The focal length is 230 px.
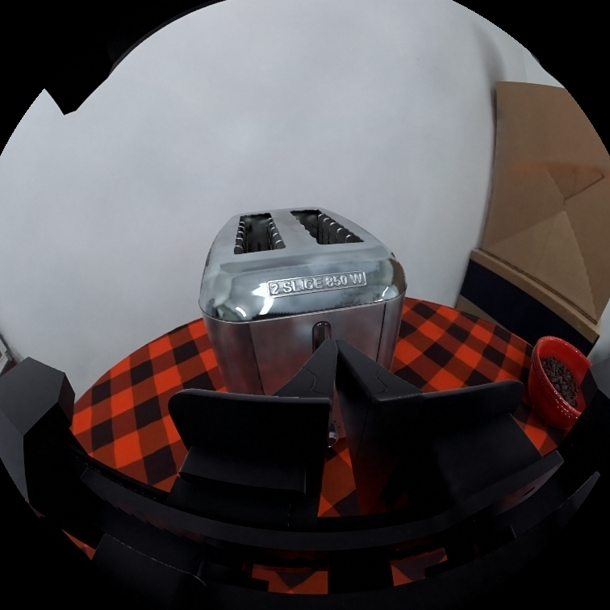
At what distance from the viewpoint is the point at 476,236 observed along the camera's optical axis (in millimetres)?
674

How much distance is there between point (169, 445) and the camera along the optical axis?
201mm

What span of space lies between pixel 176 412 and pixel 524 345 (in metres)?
0.520

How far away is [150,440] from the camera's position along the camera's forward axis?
0.203 metres

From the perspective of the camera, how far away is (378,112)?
373 millimetres

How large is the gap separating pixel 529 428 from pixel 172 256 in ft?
2.172

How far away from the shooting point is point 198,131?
0.305 meters

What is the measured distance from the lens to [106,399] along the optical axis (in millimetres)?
238

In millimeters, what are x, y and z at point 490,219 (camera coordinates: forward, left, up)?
(608, -658, 306)

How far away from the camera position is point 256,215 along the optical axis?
0.264 metres

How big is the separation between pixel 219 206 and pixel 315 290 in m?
0.364

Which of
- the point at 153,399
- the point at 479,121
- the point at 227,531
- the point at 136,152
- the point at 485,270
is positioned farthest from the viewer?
the point at 485,270

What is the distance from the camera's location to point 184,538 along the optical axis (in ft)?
0.078

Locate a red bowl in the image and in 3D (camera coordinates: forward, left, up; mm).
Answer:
[563, 348], at (210, -425, -70)

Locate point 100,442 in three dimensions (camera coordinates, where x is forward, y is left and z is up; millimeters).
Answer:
(181, 263, -176)

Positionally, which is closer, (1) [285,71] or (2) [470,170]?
(1) [285,71]

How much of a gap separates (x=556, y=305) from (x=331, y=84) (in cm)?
82.2

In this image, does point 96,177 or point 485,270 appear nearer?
point 96,177
